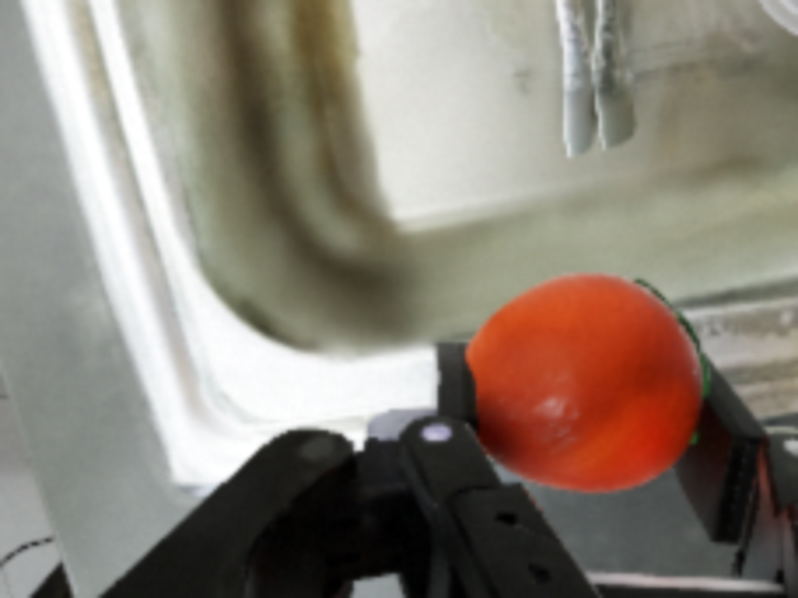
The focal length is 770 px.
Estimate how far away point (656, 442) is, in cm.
13.6
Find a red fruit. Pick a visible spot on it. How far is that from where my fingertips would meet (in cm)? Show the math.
Where the fingertips would meet: pixel (565, 385), depth ~ 16.9 cm
Red fruit: pixel (579, 414), depth ~ 13.2 cm
Forward = object depth - fingertip depth = 13.2 - 16.9 = -3.7 cm
Right of the fingertips ~ -0.4 cm
Down from the fingertips ~ 0.0 cm
Straight-line distance = sqrt(forward**2 + right**2 + down**2) = sqrt((-3.7)**2 + (-0.4)**2 + 0.0**2) = 3.7 cm
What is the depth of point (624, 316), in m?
0.137
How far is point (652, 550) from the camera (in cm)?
27.0
